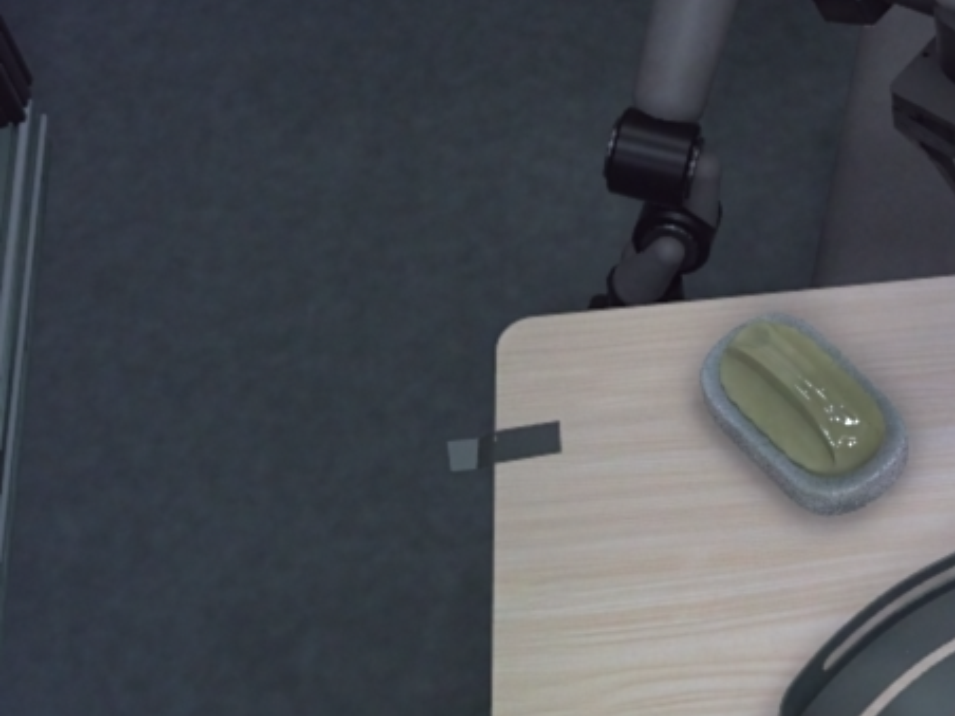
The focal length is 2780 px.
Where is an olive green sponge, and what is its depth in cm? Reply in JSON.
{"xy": [768, 417], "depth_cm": 158.1}
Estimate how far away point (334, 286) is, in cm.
250.7
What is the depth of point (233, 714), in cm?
227.1
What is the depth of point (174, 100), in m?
2.65
